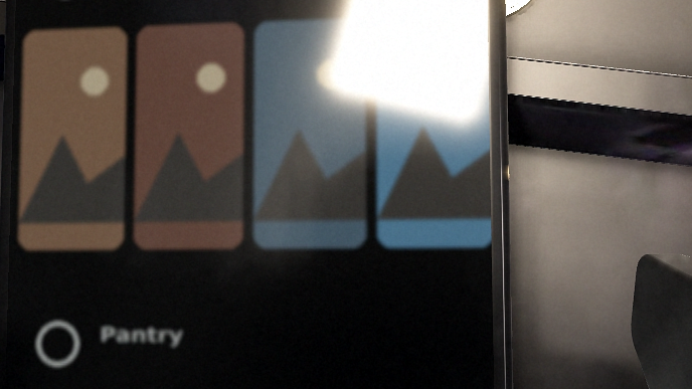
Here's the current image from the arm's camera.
Is point (648, 1) or is point (164, 148) the farther one from the camera? point (648, 1)
What depth does the camera see point (2, 289) at, in inches? approximately 5.3 in
Please report the distance between the lens and point (33, 33). Give it in inches. approximately 5.4 in
the depth at point (68, 269), in inches? approximately 5.3 in
